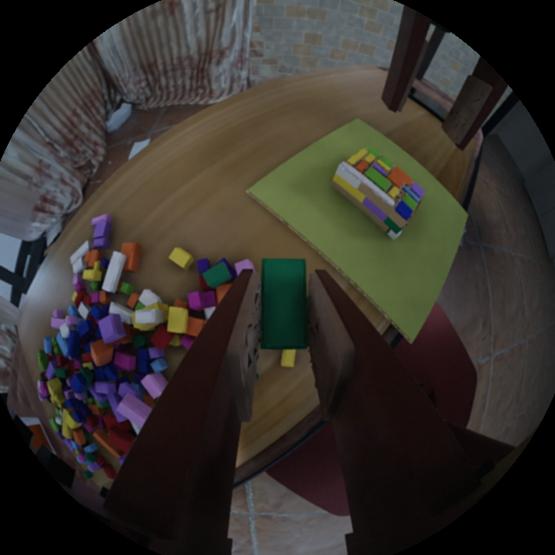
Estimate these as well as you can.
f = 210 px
Give me the depth of point (326, 104). A rough figure will do.
21 cm
Report the depth value at point (479, 193). A rough figure will do.
82 cm
Point (243, 234) nearer to the lens than the red brick seen at (159, 341)? Return a boolean.
false
Is distance camera to the green brick seen at (218, 278) smaller than 20 cm? Return a boolean.
true
If I'm looking through this camera, how far away is point (251, 145)? A rough figure will do.
18 cm
depth from camera for the orange brick seen at (131, 252)
A rough figure will do.
14 cm
Give me the direct distance from the orange brick seen at (131, 252) to point (49, 322). A rough figure will do.
16 cm
